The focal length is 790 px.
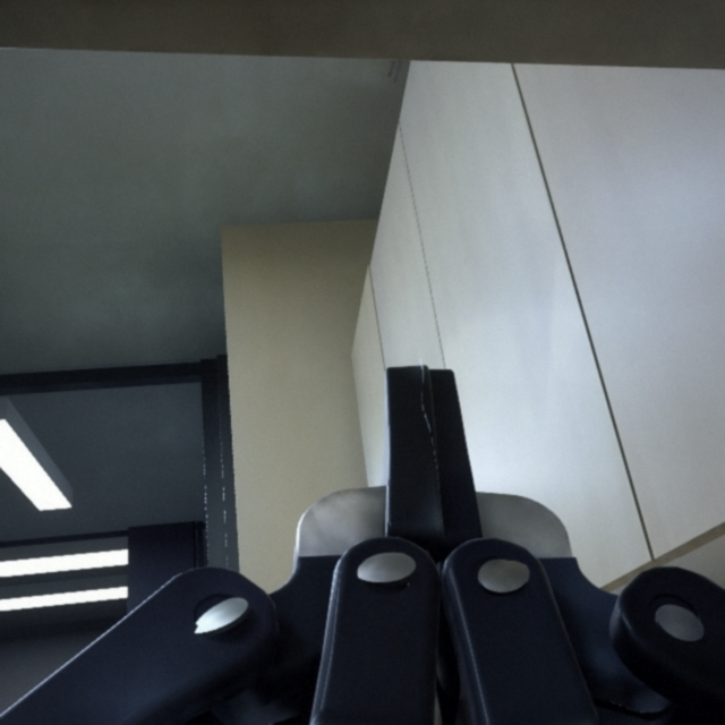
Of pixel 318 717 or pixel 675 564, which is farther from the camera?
pixel 675 564

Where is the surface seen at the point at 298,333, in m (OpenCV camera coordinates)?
(-0.155, -0.070, 1.910)

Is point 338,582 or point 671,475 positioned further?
point 671,475

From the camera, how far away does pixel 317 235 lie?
2.040m

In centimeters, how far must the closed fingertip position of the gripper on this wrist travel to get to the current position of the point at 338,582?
4.9

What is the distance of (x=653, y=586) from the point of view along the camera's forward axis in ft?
0.289

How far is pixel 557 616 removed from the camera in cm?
8.5

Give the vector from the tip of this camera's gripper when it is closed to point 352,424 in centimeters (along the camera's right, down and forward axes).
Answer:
(-3.1, 13.4, 168.8)

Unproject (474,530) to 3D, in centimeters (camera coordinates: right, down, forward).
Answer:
(1.4, 2.1, 9.8)

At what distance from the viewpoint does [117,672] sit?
0.079 metres

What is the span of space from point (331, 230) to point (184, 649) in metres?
2.005

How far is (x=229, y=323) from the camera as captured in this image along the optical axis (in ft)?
6.246

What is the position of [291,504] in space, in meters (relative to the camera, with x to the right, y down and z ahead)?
(-0.155, 0.311, 1.726)

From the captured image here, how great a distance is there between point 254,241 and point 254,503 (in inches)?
26.89

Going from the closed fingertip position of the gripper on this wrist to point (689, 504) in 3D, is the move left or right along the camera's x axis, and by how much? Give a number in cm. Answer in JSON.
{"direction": "right", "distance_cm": 18.5}

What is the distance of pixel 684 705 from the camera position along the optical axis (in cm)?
8.1

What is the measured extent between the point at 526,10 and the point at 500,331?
694mm

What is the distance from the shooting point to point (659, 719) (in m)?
0.088

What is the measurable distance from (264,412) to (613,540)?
4.289 feet

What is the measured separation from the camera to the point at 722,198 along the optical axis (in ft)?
1.370

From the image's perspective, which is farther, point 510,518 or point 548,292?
point 548,292

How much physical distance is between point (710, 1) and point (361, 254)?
193.0 cm

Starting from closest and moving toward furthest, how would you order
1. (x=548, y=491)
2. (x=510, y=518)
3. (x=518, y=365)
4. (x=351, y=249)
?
(x=510, y=518) → (x=548, y=491) → (x=518, y=365) → (x=351, y=249)

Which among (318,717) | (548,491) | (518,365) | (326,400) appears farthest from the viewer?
(326,400)

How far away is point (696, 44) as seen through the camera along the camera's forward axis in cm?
11.8

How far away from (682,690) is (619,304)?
1.595 feet

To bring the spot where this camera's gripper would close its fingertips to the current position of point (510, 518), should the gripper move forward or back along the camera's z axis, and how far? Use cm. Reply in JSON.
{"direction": "back", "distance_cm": 3.0}
